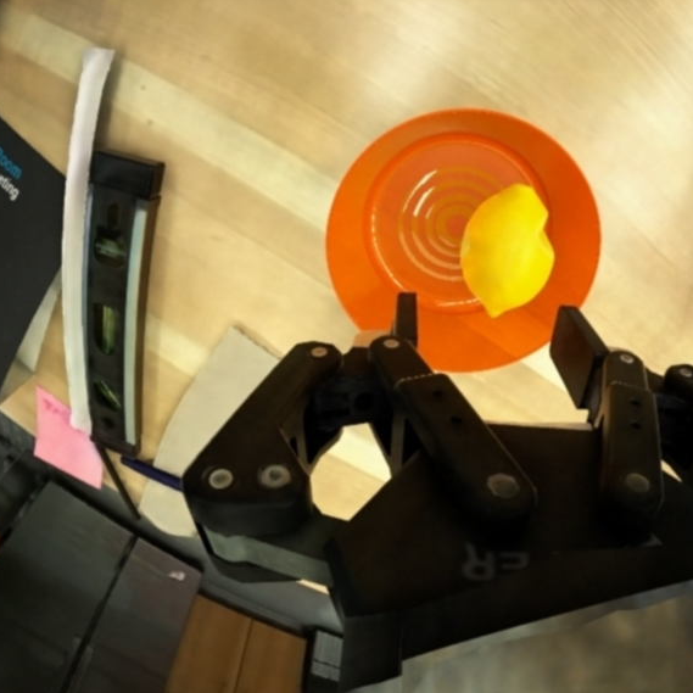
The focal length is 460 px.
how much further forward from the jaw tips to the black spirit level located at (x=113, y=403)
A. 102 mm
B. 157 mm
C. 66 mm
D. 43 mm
C
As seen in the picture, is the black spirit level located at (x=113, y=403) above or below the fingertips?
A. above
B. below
B
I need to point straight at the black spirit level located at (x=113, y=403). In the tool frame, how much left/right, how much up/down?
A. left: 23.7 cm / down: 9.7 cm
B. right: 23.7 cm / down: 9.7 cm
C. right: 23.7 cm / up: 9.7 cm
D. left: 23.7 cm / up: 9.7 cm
A
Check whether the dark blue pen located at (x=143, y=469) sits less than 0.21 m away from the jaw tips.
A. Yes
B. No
B
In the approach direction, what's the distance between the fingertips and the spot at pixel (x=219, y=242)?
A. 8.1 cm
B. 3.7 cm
A
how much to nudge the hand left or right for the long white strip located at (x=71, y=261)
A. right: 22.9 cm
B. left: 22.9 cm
B
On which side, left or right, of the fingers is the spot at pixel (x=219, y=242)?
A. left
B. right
A
